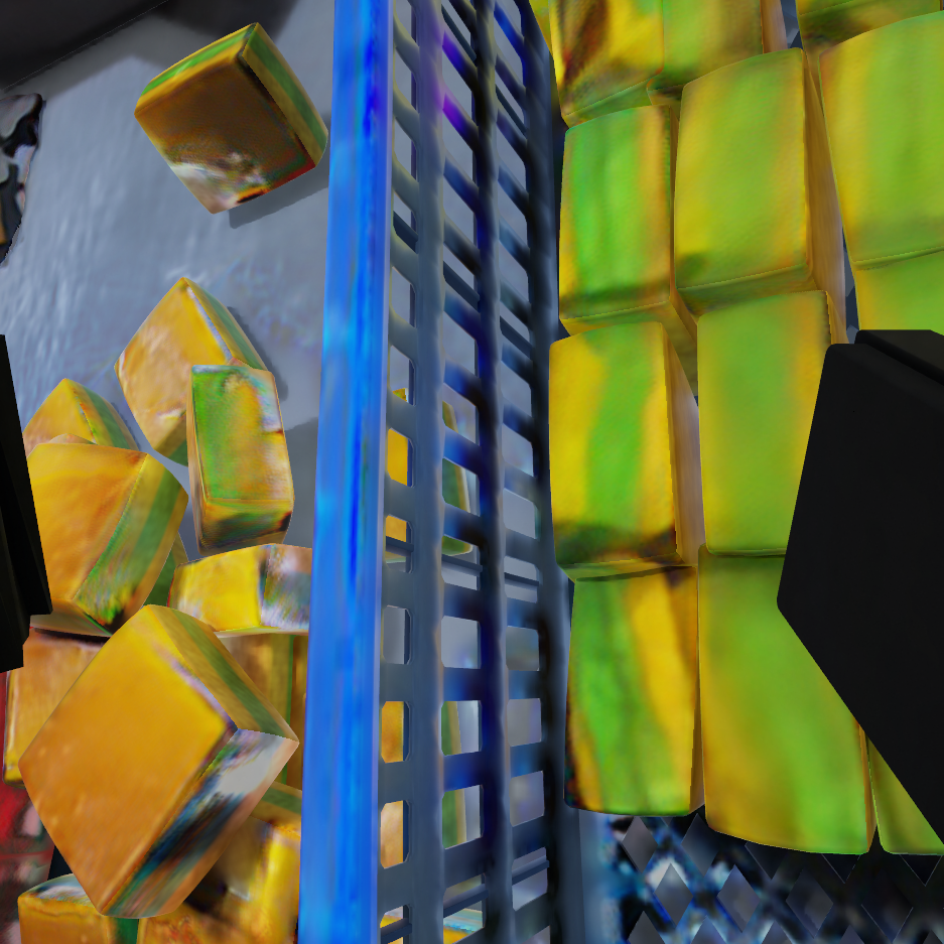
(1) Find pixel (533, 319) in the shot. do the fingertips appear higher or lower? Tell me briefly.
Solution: In the shot, the fingertips appear lower than pixel (533, 319).
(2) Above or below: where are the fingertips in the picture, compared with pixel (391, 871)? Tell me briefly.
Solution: In the picture, the fingertips are above pixel (391, 871).
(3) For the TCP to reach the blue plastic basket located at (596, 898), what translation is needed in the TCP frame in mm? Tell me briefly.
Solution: 61mm to the right, 218mm down and 142mm forward, relative to the hand.
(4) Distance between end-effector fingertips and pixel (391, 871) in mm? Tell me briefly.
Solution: It measures 159mm.
